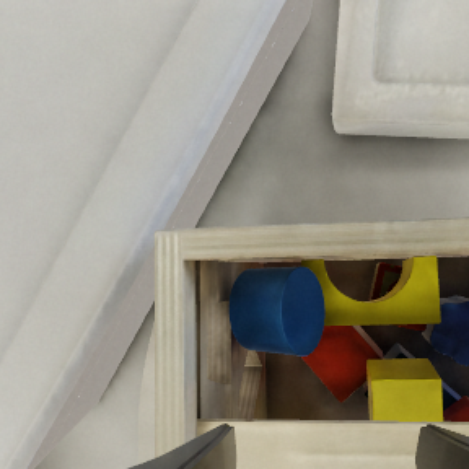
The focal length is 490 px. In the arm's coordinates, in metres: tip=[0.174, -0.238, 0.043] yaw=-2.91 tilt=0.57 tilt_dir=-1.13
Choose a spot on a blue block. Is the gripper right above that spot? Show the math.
Blue block: at (287, 295)
Going straight down, the gripper lands at: (344, 341)
Gap right in the image: about -0.020 m
Gap up in the image: about 0.026 m
Image right, in the arm's axes = (cos(yaw), sin(yaw)) = (cos(-2.91), sin(-2.91)) = (-0.973, -0.230)
Image up, in the arm's axes = (-sin(yaw), cos(yaw)) = (0.230, -0.973)
Move = gap right * image right + gap up * image up = -0.020 * (-0.973, -0.230) + 0.026 * (0.230, -0.973) = (0.025, -0.021) m
New position = tip + move = (0.174, -0.238) + (0.025, -0.021) = (0.199, -0.259) m
Length of the move = sqrt(0.025^2 + (-0.021)^2) = 0.033 m
Lined up (within 0.02 m)? 0.033 >= 0.02, so no
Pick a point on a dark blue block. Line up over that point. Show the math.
Dark blue block: at (458, 331)
Going straight down, the gripper lands at: (344, 341)
Gap right in the image: about 0.054 m
Gap up in the image: about 0.007 m
Image right, in the arm's axes = (cos(yaw), sin(yaw)) = (cos(-2.91), sin(-2.91)) = (-0.973, -0.230)
Image up, in the arm's axes = (-sin(yaw), cos(yaw)) = (0.230, -0.973)
Move = gap right * image right + gap up * image up = 0.054 * (-0.973, -0.230) + 0.007 * (0.230, -0.973) = (-0.051, -0.019) m
New position = tip + move = (0.174, -0.238) + (-0.051, -0.019) = (0.123, -0.257) m
Length of the move = sqrt((-0.051)^2 + (-0.019)^2) = 0.054 m
Lined up to begin with (within 0.02 m)? 0.054 >= 0.02, so no
